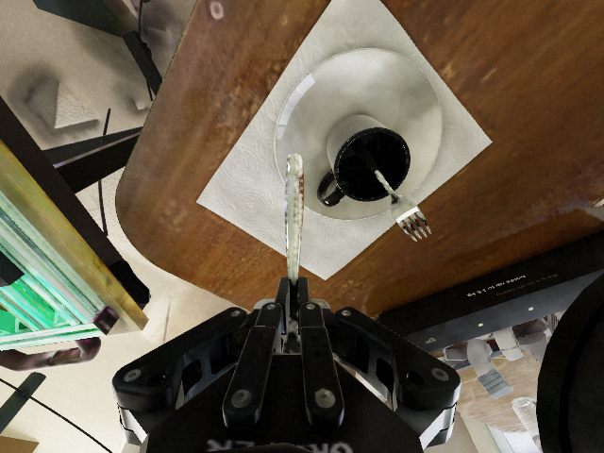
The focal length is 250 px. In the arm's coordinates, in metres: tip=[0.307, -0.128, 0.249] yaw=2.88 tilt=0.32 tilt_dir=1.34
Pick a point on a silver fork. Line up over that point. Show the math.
Silver fork: pixel (403, 209)
Spot straight below the gripper: (296, 178)
Gap right in the picture ≈ 0.120 m
Gap up in the picture ≈ 0.004 m
Picture right, in the arm's axes = (cos(yaw), sin(yaw)) = (cos(2.88), sin(2.88)) = (-0.966, 0.259)
Picture up, in the arm's axes = (-sin(yaw), cos(yaw)) = (-0.259, -0.966)
Move = gap right * picture right + gap up * picture up = 0.120 * (-0.966, 0.259) + 0.004 * (-0.259, -0.966) = (-0.117, 0.027) m
New position = tip + move = (0.307, -0.128) + (-0.117, 0.027) = (0.190, -0.101) m
Length of the move = sqrt((-0.117)^2 + 0.027^2) = 0.120 m
Lined up before moving (within 0.02 m)? 0.120 >= 0.02, so no
